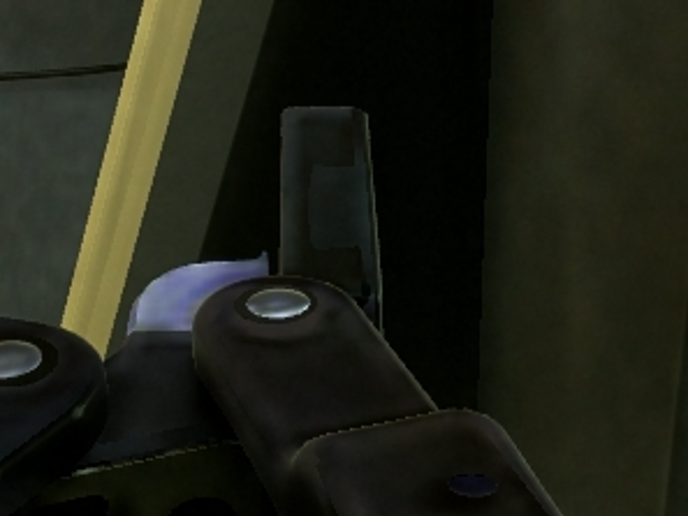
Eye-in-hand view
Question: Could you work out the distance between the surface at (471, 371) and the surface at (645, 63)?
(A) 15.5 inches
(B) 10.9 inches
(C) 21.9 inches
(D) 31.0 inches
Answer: B

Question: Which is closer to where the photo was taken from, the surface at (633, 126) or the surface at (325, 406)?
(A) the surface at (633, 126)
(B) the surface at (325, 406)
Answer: B

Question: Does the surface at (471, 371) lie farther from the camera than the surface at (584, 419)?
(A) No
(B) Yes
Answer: B

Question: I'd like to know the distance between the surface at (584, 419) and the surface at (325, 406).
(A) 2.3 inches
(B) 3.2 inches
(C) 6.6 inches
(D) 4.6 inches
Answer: D

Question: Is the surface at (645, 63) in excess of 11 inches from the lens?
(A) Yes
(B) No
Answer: B

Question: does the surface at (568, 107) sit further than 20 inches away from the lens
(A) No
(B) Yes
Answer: A

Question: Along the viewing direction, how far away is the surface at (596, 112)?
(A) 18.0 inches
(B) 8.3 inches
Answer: B

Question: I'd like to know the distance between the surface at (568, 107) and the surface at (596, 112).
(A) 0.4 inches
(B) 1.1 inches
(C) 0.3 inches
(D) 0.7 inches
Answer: B

